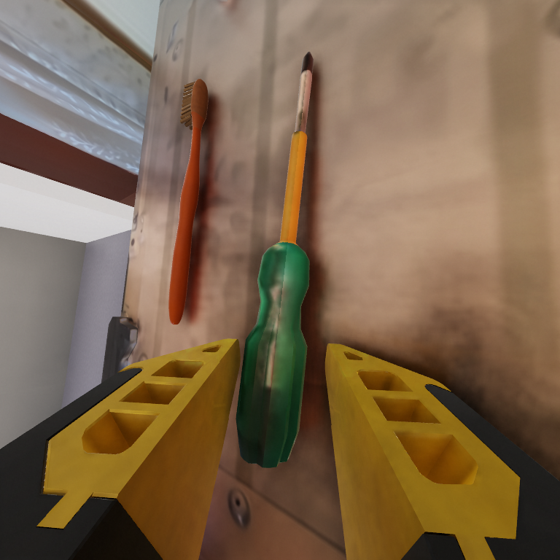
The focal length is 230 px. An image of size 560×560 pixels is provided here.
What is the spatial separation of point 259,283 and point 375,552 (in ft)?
0.252

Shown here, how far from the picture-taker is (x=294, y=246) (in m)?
0.096

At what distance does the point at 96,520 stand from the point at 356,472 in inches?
2.00

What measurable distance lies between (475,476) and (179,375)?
74 mm

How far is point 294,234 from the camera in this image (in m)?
0.101

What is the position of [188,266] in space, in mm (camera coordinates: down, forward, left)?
(-9, 159, 64)

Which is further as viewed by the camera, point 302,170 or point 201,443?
point 302,170

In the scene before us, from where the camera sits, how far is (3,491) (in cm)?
3.2

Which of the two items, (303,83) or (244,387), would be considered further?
(303,83)

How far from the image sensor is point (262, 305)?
3.70 inches

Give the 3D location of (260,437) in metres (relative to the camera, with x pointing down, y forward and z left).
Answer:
(0.056, 0.081, 0.007)

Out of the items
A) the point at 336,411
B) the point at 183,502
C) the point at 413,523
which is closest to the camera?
the point at 413,523

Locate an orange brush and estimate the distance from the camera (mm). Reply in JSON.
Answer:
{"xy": [193, 99], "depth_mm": 164}

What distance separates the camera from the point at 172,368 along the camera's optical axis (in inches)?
2.79

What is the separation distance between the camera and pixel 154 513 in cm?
4.1

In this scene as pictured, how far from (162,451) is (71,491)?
0.042ft

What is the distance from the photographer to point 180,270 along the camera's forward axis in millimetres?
154

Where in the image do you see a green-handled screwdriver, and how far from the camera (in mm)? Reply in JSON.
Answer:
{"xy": [263, 370], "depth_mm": 85}

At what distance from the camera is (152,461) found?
0.039 metres
